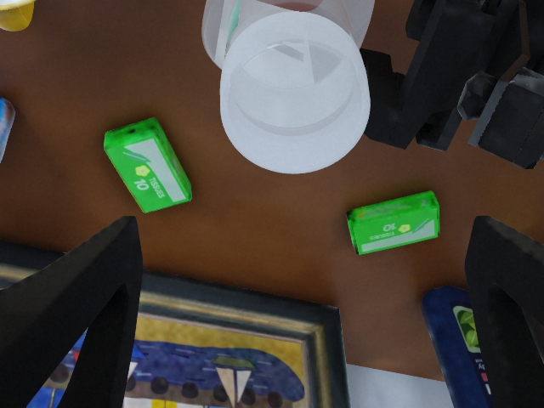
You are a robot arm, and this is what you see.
Edge to edge, the green rectangular pack at pixel (144, 144) spans 47 millimetres.
The depth of the green rectangular pack at pixel (144, 144) is 494 millimetres.
